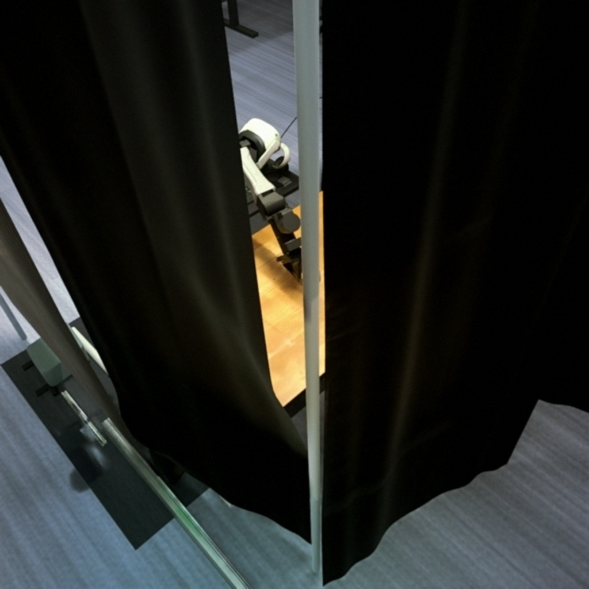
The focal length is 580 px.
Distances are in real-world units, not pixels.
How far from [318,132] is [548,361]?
1.373m

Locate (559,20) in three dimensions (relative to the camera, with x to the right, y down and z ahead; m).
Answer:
(0.421, -0.433, 0.913)

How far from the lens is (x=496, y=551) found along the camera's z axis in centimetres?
211.0

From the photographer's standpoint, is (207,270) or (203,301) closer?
(207,270)

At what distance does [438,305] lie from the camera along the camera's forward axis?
1250 millimetres

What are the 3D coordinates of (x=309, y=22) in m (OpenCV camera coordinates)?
(0.016, -0.291, 0.615)

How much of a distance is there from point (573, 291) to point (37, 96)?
136.4cm

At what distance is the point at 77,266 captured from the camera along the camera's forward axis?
5.063 feet

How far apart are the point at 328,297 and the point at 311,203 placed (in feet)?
0.762

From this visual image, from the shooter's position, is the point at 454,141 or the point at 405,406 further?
the point at 405,406

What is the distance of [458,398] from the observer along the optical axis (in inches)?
67.56

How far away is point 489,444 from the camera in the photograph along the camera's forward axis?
211.8 cm

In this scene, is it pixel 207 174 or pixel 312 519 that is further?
pixel 312 519

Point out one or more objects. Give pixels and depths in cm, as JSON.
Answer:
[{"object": "white vr headset", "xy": [260, 136], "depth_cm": 213.9}]

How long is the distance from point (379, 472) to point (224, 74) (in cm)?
131.2

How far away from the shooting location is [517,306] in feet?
4.777

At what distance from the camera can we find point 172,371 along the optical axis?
1.661 metres

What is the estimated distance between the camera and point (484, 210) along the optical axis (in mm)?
1131
